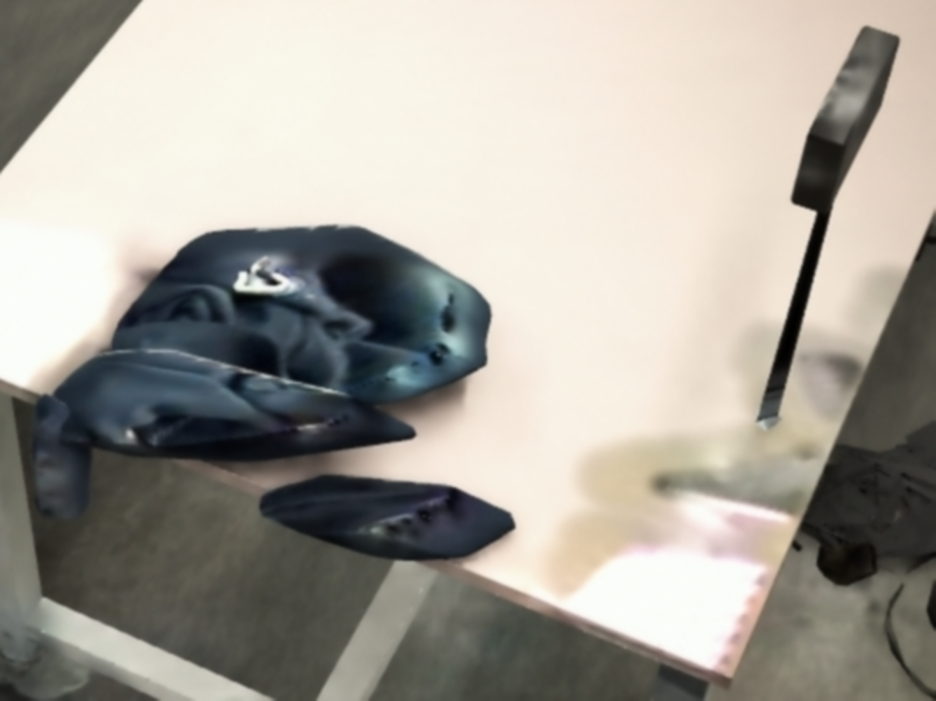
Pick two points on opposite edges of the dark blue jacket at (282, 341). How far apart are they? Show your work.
Actual size ≈ 46.9 cm
Opposite edges: (37, 400), (481, 295)
Size in the image = sqrt((481 - 37)^2 + (400 - 295)^2) = 456 px
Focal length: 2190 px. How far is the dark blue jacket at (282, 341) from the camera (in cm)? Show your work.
Depth = focal length * actual size / size in the image = 2190 * 46.9 / 456 = 225.2 cm
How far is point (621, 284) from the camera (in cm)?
236.9
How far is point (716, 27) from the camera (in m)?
2.637
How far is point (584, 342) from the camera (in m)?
2.316
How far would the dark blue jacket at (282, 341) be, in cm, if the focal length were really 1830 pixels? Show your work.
Depth = focal length * actual size / size in the image = 1830 * 46.9 / 456 = 188.2 cm
